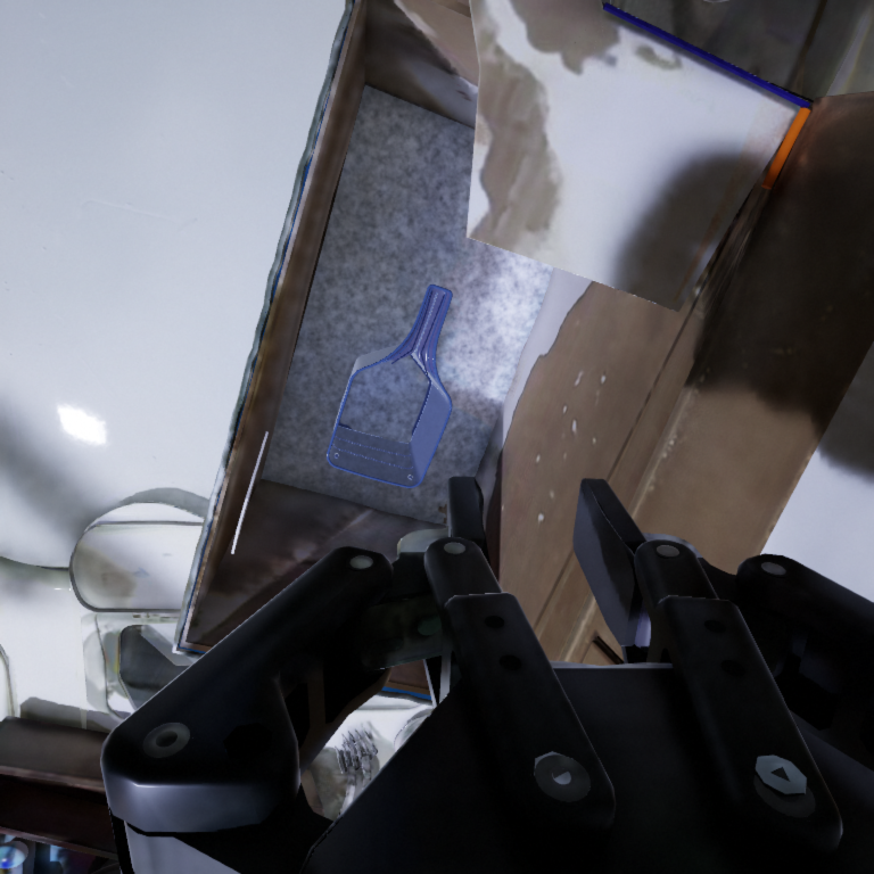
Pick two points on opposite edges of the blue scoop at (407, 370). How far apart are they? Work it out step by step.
True size ≈ 12.9 cm
Endpoints: (372, 478), (436, 285)
Apparent size = sqrt((436 - 372)^2 + (478 - 285)^2) = 203 px
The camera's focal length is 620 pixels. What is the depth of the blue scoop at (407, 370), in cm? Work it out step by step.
Distance from the camera = focal length * true size / apparent size = 620 * 12.9 / 203 = 39.4 cm
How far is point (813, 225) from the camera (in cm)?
19.4
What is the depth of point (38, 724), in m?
0.54
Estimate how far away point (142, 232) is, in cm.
43.6
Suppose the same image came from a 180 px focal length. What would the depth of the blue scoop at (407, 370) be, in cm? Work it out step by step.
Distance from the camera = focal length * true size / apparent size = 180 * 12.9 / 203 = 11.4 cm
